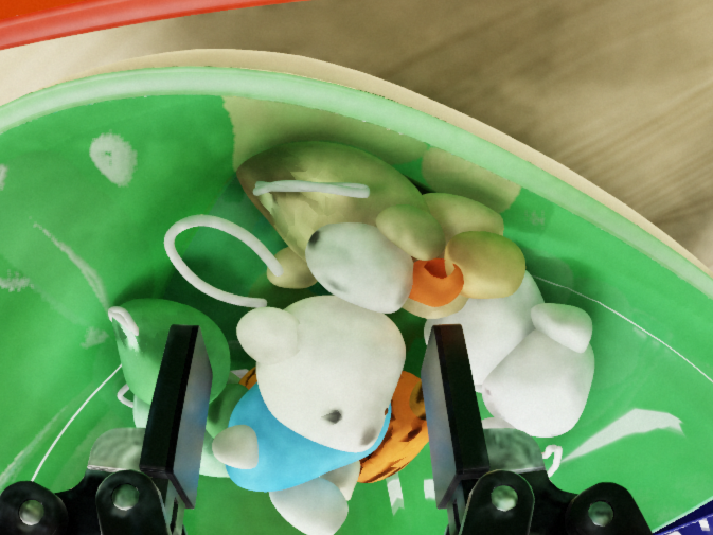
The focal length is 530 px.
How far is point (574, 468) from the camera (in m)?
0.149
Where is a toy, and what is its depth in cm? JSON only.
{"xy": [335, 421], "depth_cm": 11.5}
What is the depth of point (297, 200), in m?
0.123
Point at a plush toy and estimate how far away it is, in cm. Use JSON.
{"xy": [406, 239], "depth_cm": 10.6}
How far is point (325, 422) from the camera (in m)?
0.115
